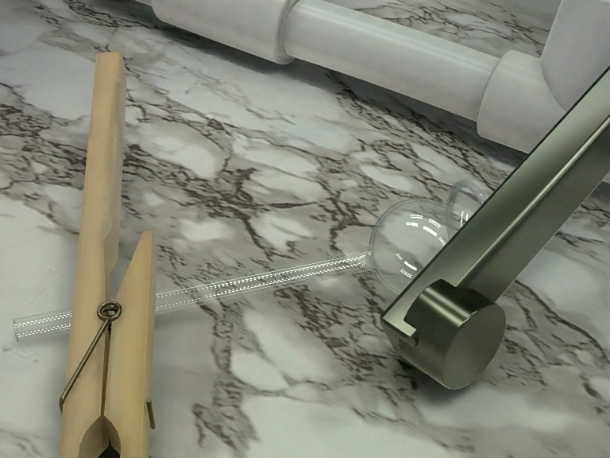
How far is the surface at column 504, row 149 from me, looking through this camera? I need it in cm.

34.1

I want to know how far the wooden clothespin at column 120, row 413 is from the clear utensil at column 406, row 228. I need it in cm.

9.4

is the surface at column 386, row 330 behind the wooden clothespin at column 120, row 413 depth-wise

yes

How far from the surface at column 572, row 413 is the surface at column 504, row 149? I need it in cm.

12.9

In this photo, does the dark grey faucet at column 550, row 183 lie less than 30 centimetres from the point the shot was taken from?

yes

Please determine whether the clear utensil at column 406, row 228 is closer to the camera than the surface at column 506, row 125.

yes

